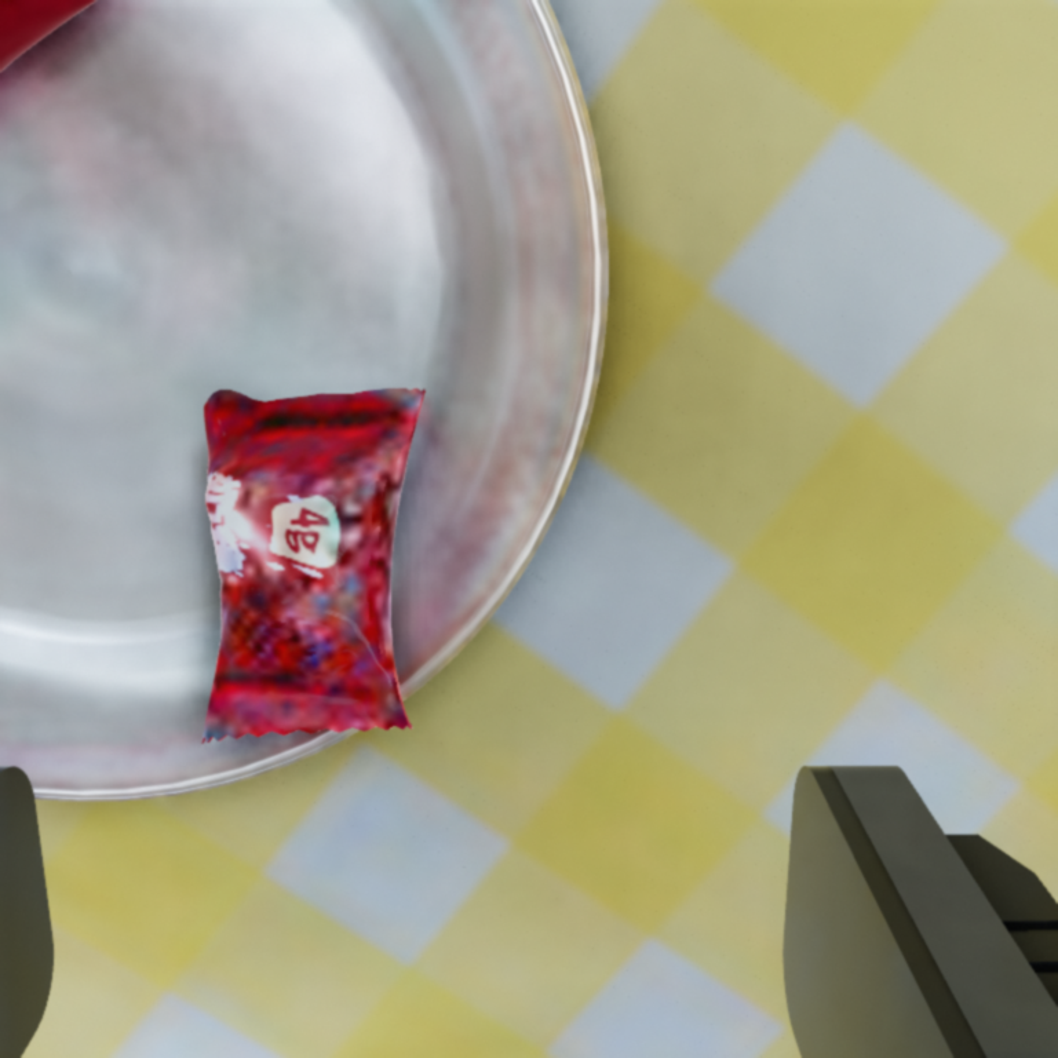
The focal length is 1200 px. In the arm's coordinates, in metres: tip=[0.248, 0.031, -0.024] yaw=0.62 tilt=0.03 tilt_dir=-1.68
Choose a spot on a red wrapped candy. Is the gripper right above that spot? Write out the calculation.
Red wrapped candy: at (325, 612)
Where the gripper would land: (470, 580)
Error right in the picture: about -0.018 m
Error up in the picture: about -0.003 m
Picture right, in the arm's axes = (cos(yaw), sin(yaw)) = (cos(0.62), sin(0.62)) = (0.814, 0.581)
Picture up, in the arm's axes = (-sin(yaw), cos(yaw)) = (-0.581, 0.814)
Move = error right * picture right + error up * picture up = -0.018 * (0.814, 0.581) + (-0.003) * (-0.581, 0.814) = (-0.013, -0.013) m
Target = tip + move = (0.248, 0.031) + (-0.013, -0.013) = (0.235, 0.018) m
Length of the move = sqrt((-0.013)^2 + (-0.013)^2) = 0.018 m
Lined up (within 0.02 m)? 0.018 < 0.02, so yes
